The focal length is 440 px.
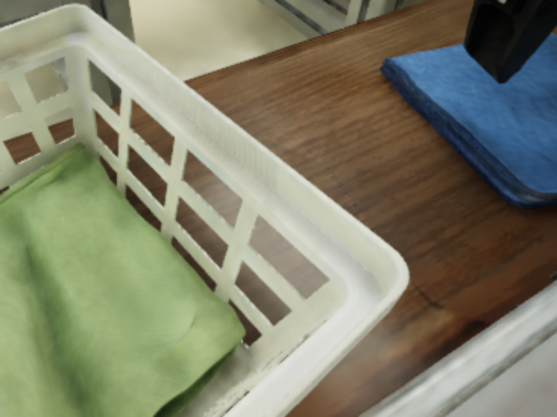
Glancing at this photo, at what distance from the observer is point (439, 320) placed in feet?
0.521

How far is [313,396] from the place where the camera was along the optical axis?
0.453ft

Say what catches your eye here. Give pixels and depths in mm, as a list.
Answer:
- blue cloth (544, 131): 213 mm
- green cloth (72, 357): 123 mm

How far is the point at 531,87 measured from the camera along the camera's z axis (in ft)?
0.764

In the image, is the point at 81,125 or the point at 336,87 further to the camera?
the point at 336,87

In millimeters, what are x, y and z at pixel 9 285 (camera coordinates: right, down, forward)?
(-84, 24, 126)

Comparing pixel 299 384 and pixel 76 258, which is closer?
pixel 299 384

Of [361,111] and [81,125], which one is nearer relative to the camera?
[81,125]

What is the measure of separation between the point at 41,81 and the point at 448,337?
1.380 ft

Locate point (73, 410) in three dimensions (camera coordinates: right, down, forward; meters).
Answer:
(-0.057, 0.056, 0.117)

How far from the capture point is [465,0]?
0.981 ft

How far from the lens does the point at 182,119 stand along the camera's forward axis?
125 mm

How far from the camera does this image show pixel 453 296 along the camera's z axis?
165mm

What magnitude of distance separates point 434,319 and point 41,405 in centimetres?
12.2

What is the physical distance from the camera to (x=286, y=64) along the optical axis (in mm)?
240

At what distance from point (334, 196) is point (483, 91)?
0.325 feet

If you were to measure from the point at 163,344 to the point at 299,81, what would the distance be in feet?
0.510

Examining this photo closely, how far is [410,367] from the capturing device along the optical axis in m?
0.148
